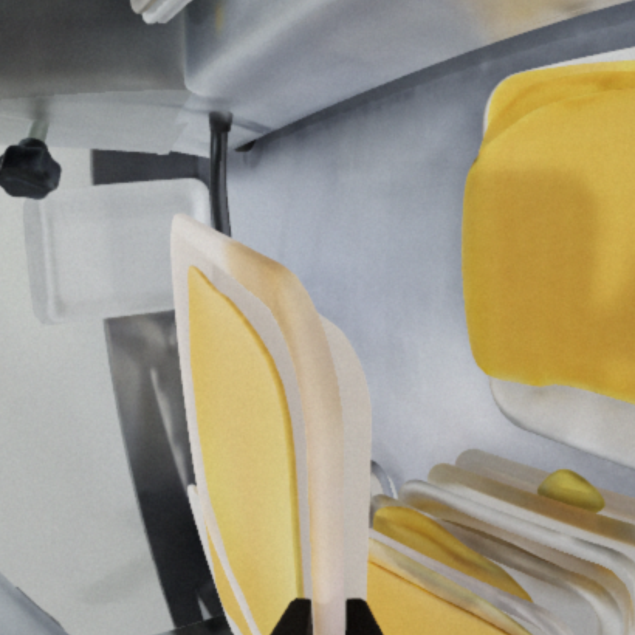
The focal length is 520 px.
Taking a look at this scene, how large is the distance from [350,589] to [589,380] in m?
0.12

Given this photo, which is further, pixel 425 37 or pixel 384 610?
pixel 384 610

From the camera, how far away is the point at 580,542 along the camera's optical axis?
0.14 meters

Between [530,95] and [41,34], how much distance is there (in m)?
0.23

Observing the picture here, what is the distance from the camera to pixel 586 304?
0.16 meters

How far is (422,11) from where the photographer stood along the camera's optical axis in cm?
13.6

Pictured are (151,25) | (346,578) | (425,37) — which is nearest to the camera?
(346,578)

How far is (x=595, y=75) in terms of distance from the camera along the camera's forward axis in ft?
0.43

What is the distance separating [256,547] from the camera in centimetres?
13.9

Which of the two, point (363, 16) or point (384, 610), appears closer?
point (363, 16)

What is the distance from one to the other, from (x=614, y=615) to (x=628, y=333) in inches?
3.53

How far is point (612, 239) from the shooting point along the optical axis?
0.488 ft

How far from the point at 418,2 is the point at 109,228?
46.6 centimetres

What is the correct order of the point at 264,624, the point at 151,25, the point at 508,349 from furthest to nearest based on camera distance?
the point at 151,25, the point at 508,349, the point at 264,624

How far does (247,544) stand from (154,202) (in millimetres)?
457

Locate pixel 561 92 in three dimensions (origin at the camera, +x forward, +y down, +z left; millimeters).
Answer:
(144, -73, -80)

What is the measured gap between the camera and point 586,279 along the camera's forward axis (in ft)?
0.53

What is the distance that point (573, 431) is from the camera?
17.1 cm

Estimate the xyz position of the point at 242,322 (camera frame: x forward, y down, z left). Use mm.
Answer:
(92, 1, 13)

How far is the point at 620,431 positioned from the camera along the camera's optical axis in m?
0.16

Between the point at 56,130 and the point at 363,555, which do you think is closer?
the point at 363,555

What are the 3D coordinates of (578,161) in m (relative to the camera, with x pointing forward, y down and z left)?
(0.153, -0.052, -0.088)

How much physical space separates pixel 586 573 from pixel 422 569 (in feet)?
0.20
